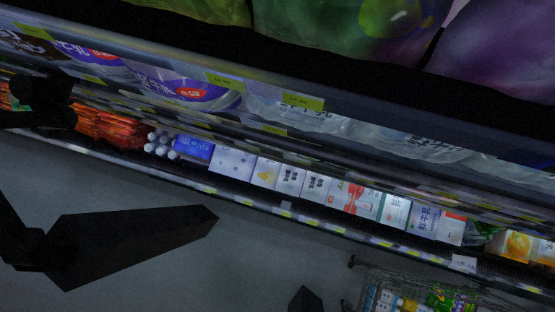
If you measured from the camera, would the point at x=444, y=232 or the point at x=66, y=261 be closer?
That's the point at x=66, y=261.
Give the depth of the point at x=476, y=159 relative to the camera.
I'd estimate 47.7 cm.
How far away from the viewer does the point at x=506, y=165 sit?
Close to 44.4 cm.
